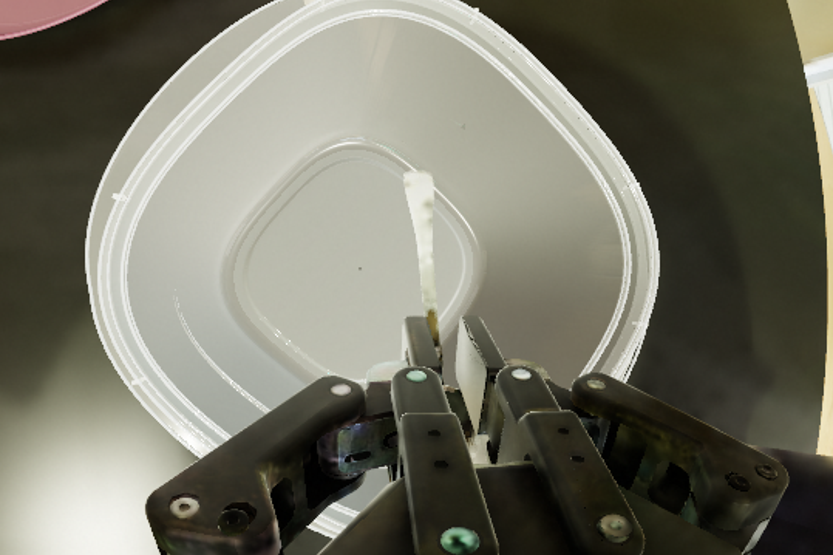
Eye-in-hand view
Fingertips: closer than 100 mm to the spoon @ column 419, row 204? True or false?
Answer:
True.
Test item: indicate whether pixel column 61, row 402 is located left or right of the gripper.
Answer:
Left.
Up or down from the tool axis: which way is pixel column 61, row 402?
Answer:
Down.
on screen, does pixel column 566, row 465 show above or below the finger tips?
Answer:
Below.
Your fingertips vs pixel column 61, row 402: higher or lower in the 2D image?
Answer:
Higher.
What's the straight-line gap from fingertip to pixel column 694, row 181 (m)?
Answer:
0.215 m.
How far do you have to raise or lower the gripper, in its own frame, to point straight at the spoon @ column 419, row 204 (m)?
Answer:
Up 0.034 m.
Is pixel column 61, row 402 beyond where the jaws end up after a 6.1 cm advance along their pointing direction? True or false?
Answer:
False.
